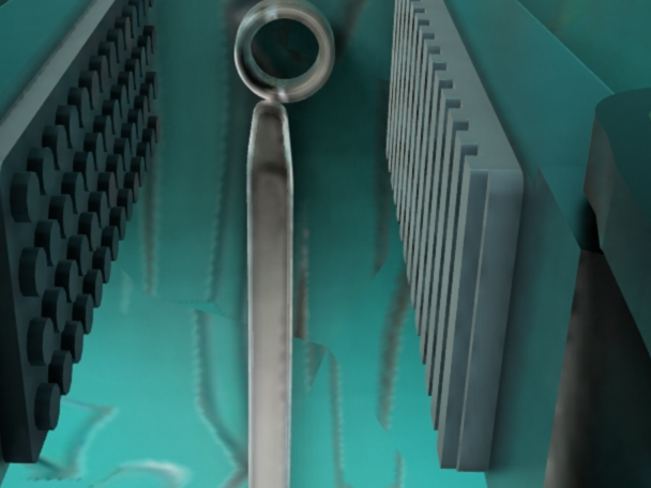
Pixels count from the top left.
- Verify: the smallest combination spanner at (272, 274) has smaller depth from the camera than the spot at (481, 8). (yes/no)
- no
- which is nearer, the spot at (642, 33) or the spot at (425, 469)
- The spot at (642, 33) is in front.
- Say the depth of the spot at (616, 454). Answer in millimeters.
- Approximately 52mm.
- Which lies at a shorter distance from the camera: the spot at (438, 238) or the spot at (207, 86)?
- Closer: the spot at (438, 238)
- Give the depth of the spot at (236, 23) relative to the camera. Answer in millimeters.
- 128mm, roughly.
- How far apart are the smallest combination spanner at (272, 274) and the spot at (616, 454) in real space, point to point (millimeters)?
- Around 90mm, point to point.
